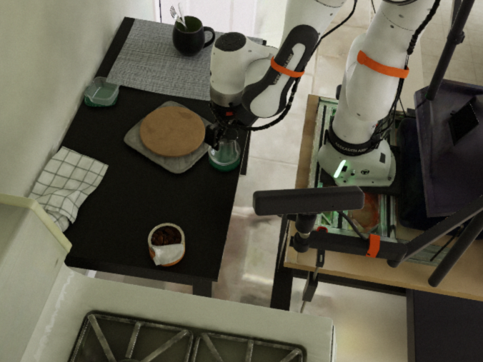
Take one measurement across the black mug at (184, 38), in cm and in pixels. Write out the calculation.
Actual size: about 11.7 cm
Opposite edges: (174, 46), (202, 25)
Size in the image = sqrt((202 - 174)^2 + (46 - 25)^2) = 35 px
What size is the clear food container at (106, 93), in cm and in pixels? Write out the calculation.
Actual size: about 8.6 cm
Opposite edges: (87, 87), (117, 93)
Size in the image = sqrt((117 - 87)^2 + (93 - 87)^2) = 31 px
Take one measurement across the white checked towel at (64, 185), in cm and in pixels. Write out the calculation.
Actual size: about 13.9 cm
Opposite edges: (42, 170), (85, 199)
Size in the image = sqrt((85 - 42)^2 + (199 - 170)^2) = 52 px
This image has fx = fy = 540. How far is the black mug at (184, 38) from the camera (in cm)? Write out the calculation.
Depth = focal length * actual size / size in the image = 540 * 11.7 / 35 = 180.5 cm
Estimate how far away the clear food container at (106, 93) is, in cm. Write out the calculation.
Depth = focal length * actual size / size in the image = 540 * 8.6 / 31 = 149.8 cm
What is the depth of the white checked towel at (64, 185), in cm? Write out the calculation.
Depth = focal length * actual size / size in the image = 540 * 13.9 / 52 = 144.3 cm
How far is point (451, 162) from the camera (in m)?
1.455
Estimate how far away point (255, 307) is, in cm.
108.6
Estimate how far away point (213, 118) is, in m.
1.622
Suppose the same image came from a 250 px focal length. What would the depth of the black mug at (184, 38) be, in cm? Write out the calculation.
Depth = focal length * actual size / size in the image = 250 * 11.7 / 35 = 83.6 cm
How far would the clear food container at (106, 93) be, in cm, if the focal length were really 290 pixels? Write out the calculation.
Depth = focal length * actual size / size in the image = 290 * 8.6 / 31 = 80.5 cm
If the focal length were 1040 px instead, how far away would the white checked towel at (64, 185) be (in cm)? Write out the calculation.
Depth = focal length * actual size / size in the image = 1040 * 13.9 / 52 = 278.0 cm
